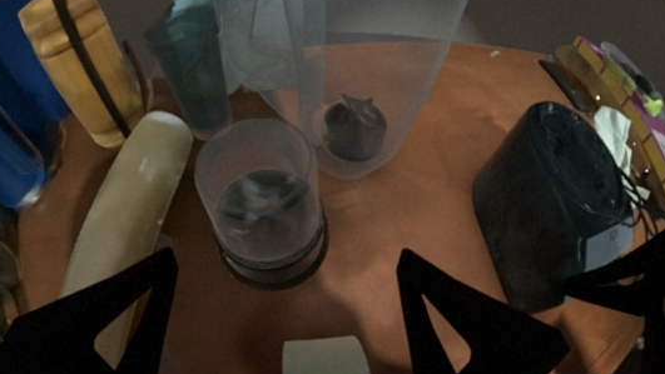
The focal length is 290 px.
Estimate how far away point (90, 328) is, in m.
0.06
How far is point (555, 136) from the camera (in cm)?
16.8
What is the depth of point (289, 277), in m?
0.22
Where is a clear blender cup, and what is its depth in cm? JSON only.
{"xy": [279, 213], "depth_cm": 14.2}
